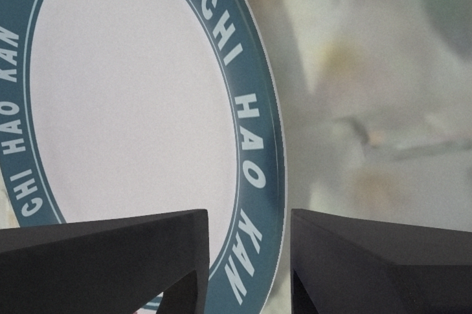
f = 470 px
> Given the gripper's current pointing direction, how far ahead of the fingertips is the spot at (35, 167)?
[1] 2.5 in
[2] 4.9 in
2
> Given the gripper's current pointing direction, how far ahead of the fingertips is the spot at (166, 11)?
[1] 5.8 in
[2] 12.4 in
[3] 26.4 in
[4] 2.7 in
4
> Given the gripper's current pointing direction, how far ahead of the fingertips is the spot at (265, 64)?
1.0 in.
> Give the horizontal offset in the image from the fingertips to the spot at (35, 167).
[1] right: 4.3 in
[2] left: 4.3 in
2
